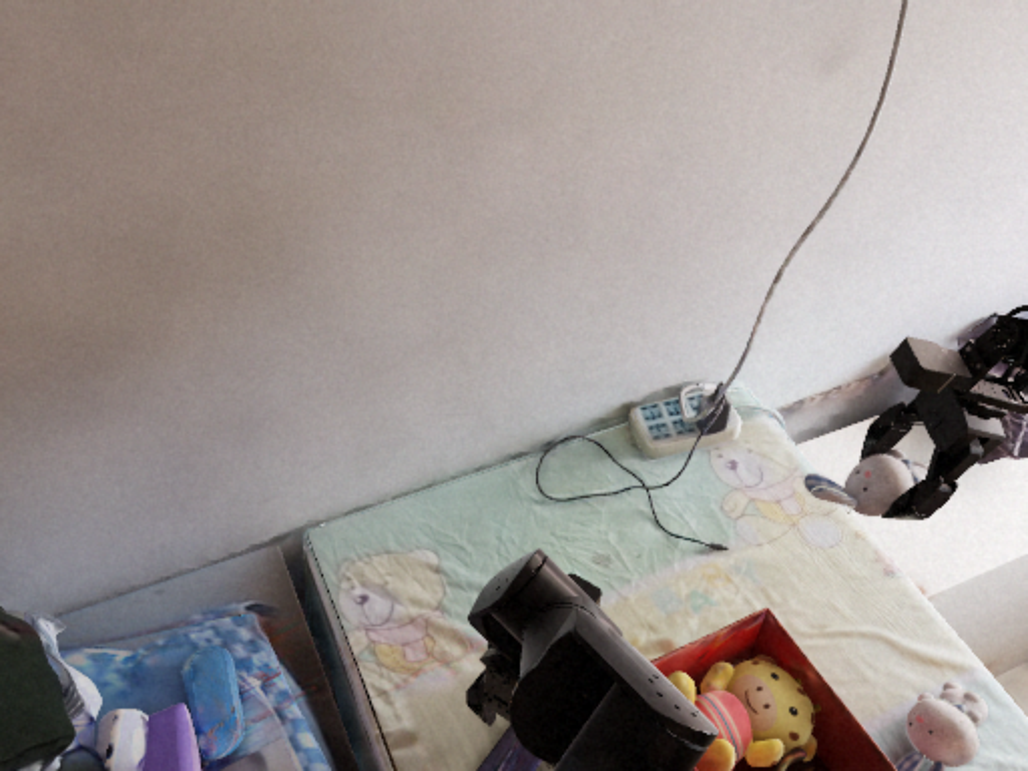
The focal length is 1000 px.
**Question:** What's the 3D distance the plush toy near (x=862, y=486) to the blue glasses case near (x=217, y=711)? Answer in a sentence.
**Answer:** Measured point to point, the plush toy near (x=862, y=486) and the blue glasses case near (x=217, y=711) are 0.82 meters apart.

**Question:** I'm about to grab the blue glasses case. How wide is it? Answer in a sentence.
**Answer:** The span of the blue glasses case from edge to edge is 0.06 meters.

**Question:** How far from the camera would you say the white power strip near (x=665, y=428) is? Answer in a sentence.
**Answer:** In this image, the depth of the white power strip near (x=665, y=428) is roughly 1.56 meters.

